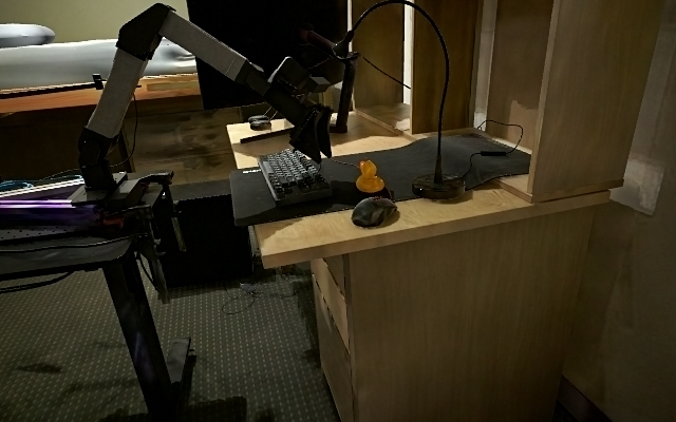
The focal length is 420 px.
Hey, which is nearer the camera, the yellow rubber duck seen at (374, 186) or the black computer mouse seen at (365, 218)? Reply in plain English.
Answer: I'd say the black computer mouse.
For this image, determine the depth of the keyboard seen at (293, 178). Reply in plain English.
Answer: 101.8 cm, roughly.
how far apart the headphones seen at (259, 125) and the black computer mouse seen at (365, 218)
Reply in plain English.
Answer: Somewhere around 98.7 cm.
